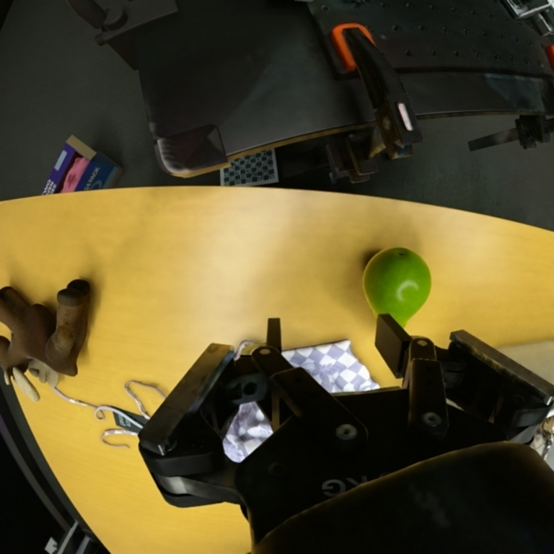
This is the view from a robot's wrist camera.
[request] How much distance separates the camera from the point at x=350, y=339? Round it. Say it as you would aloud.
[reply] Thirty-one centimetres.
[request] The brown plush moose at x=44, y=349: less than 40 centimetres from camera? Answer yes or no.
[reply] Yes.
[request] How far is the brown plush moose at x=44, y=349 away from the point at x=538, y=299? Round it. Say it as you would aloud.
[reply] Sixty-six centimetres.
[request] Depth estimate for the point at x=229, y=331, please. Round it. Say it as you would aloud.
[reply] Thirty-one centimetres.
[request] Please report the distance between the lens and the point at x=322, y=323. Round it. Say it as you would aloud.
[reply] Thirty centimetres.
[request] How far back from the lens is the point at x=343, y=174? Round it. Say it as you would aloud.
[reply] Twenty-seven centimetres.
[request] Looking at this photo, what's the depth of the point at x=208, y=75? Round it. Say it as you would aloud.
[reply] Seventeen centimetres.
